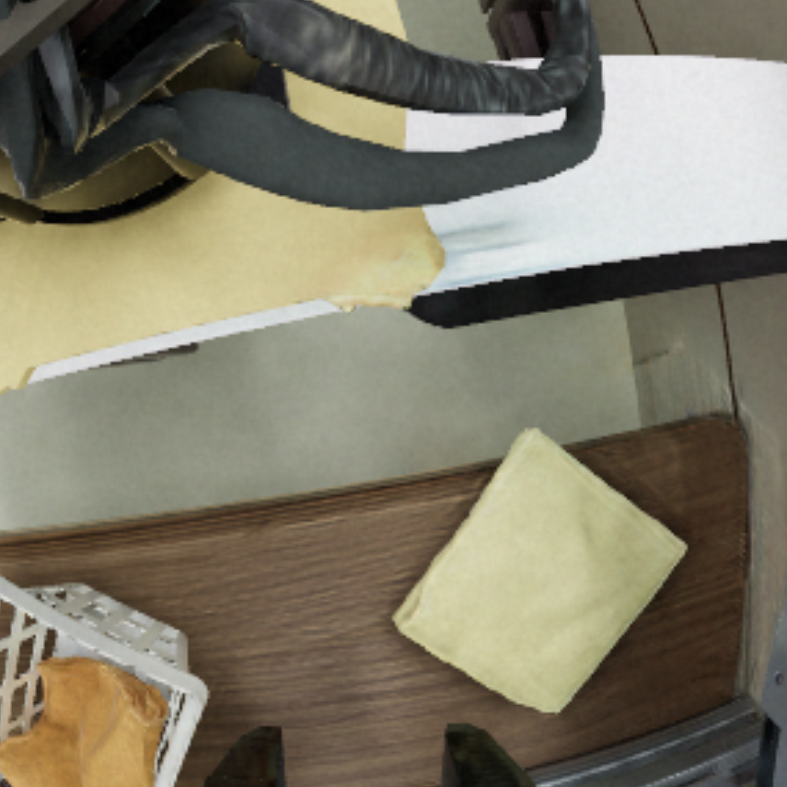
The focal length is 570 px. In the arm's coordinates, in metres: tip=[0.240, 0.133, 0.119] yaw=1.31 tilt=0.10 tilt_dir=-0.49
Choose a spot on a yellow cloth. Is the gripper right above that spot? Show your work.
Yellow cloth: at (559, 545)
Spot straight below the gripper: (366, 619)
Offset right in the picture: about 0.082 m
Offset up in the picture: about 0.036 m
Picture right, in the arm's axes = (cos(yaw), sin(yaw)) = (cos(1.31), sin(1.31)) = (0.258, 0.966)
Picture up, in the arm's axes = (-sin(yaw), cos(yaw)) = (-0.966, 0.258)
Move = offset right * picture right + offset up * picture up = 0.082 * (0.258, 0.966) + 0.036 * (-0.966, 0.258) = (-0.014, 0.089) m
Target = tip + move = (0.240, 0.133) + (-0.014, 0.089) = (0.226, 0.222) m
Length of the move = sqrt((-0.014)^2 + 0.089^2) = 0.090 m
Lined up (within 0.02 m)? 0.090 >= 0.02, so no
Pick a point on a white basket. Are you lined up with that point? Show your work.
White basket: at (75, 625)
Spot straight below the gripper: (366, 619)
Offset right in the picture: about -0.107 m
Offset up in the picture: about 0.020 m
Picture right, in the arm's axes = (cos(yaw), sin(yaw)) = (cos(1.31), sin(1.31)) = (0.258, 0.966)
Picture up, in the arm's axes = (-sin(yaw), cos(yaw)) = (-0.966, 0.258)
Move = offset right * picture right + offset up * picture up = -0.107 * (0.258, 0.966) + 0.020 * (-0.966, 0.258) = (-0.047, -0.098) m
Target = tip + move = (0.240, 0.133) + (-0.047, -0.098) = (0.193, 0.035) m
Length of the move = sqrt((-0.047)^2 + (-0.098)^2) = 0.109 m
Lined up (within 0.02 m)? 0.109 >= 0.02, so no
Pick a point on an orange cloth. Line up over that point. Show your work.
Orange cloth: at (73, 755)
Spot straight below the gripper: (366, 619)
Offset right in the picture: about -0.147 m
Offset up in the picture: about -0.082 m
Picture right, in the arm's axes = (cos(yaw), sin(yaw)) = (cos(1.31), sin(1.31)) = (0.258, 0.966)
Picture up, in the arm's axes = (-sin(yaw), cos(yaw)) = (-0.966, 0.258)
Move = offset right * picture right + offset up * picture up = -0.147 * (0.258, 0.966) + (-0.082) * (-0.966, 0.258) = (0.041, -0.163) m
Target = tip + move = (0.240, 0.133) + (0.041, -0.163) = (0.281, -0.030) m
Length of the move = sqrt(0.041^2 + (-0.163)^2) = 0.168 m
Lined up to begin with (within 0.02 m)? 0.168 >= 0.02, so no
